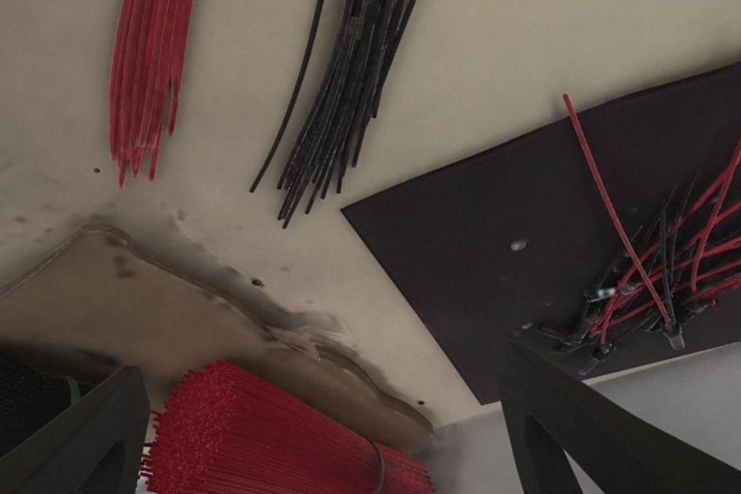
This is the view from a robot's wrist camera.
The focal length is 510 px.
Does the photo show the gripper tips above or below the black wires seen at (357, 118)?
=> The gripper tips appear below the black wires seen at (357, 118) in the photo.
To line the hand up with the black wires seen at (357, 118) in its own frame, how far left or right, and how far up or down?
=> Go 9mm to the right and 45mm up.
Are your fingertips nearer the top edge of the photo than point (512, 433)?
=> Yes.
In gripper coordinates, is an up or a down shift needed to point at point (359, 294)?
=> It's down.
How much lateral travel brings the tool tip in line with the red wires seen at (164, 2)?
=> That's 30mm to the left.
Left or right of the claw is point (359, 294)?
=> That's right.
